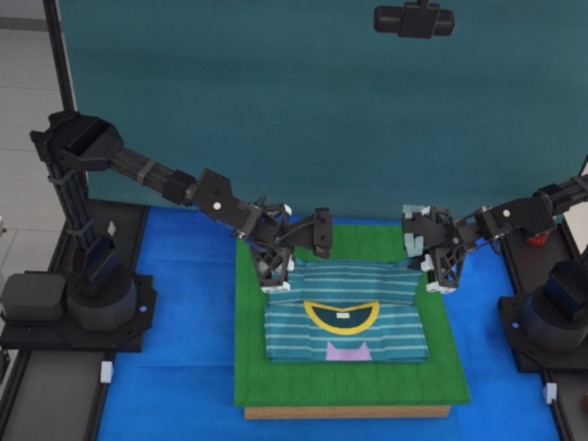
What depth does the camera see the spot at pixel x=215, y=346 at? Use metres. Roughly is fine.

about 1.4 metres

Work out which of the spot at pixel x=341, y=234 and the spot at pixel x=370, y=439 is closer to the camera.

the spot at pixel x=370, y=439

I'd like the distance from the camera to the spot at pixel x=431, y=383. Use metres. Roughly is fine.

about 1.2 metres

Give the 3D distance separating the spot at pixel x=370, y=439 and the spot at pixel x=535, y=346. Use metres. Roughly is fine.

about 0.4 metres

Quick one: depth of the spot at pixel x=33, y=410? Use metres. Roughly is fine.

about 1.2 metres

